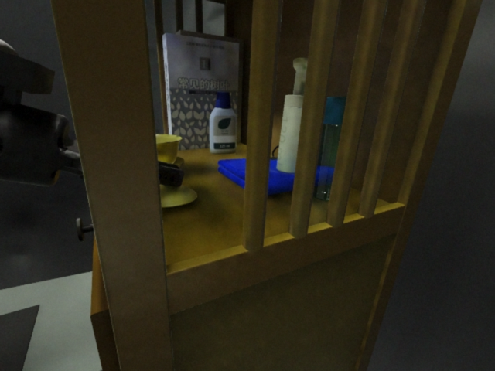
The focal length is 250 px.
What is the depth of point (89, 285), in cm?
111.6
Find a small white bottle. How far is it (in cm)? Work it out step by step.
Location: (227, 124)
Endpoints: (223, 108), (223, 153)
Size in the image = 153 - 108 = 45 px
Actual size ~ 10.2 cm
Distance = focal length * actual size / size in the image = 250 * 10.2 / 45 = 56.7 cm
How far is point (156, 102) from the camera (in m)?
1.16
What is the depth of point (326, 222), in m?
0.26
